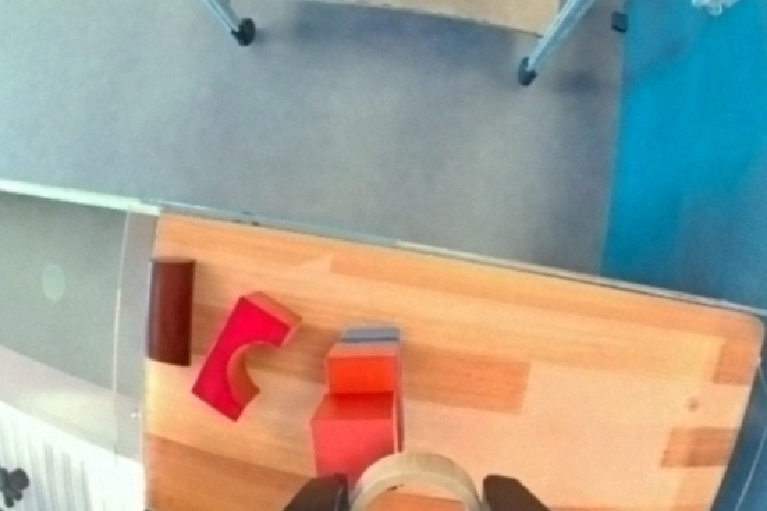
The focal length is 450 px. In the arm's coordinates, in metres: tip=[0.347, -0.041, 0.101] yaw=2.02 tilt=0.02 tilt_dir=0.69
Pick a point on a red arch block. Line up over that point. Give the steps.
Red arch block: at (234, 396)
Where the gripper would land: (410, 400)
Gap right in the image ≈ -0.088 m
Gap up in the image ≈ 0.009 m
Image right, in the arm's axes = (cos(yaw), sin(yaw)) = (cos(2.02), sin(2.02)) = (-0.434, 0.901)
Image up, in the arm's axes = (-sin(yaw), cos(yaw)) = (-0.901, -0.434)
Move = gap right × image right + gap up × image up = -0.088 × (-0.434, 0.901) + 0.009 × (-0.901, -0.434) = (0.030, -0.083) m
Goal = tip + move = (0.347, -0.041) + (0.030, -0.083) = (0.377, -0.124) m
Distance to move = √(0.030² + (-0.083)²) = 0.088 m
Lined up before moving (within 0.02 m)? 0.088 ≥ 0.02, so no
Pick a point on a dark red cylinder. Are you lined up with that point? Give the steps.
Dark red cylinder: at (177, 322)
Where the gripper would land: (410, 400)
Gap right in the image ≈ -0.122 m
Gap up in the image ≈ 0.044 m
Image right, in the arm's axes = (cos(yaw), sin(yaw)) = (cos(2.02), sin(2.02)) = (-0.434, 0.901)
Image up, in the arm's axes = (-sin(yaw), cos(yaw)) = (-0.901, -0.434)
Move = gap right × image right + gap up × image up = -0.122 × (-0.434, 0.901) + 0.044 × (-0.901, -0.434) = (0.013, -0.129) m
Goal = tip + move = (0.347, -0.041) + (0.013, -0.129) = (0.360, -0.170) m
Distance to move = √(0.013² + (-0.129)²) = 0.130 m
Lined up (within 0.02 m)? 0.130 ≥ 0.02, so no
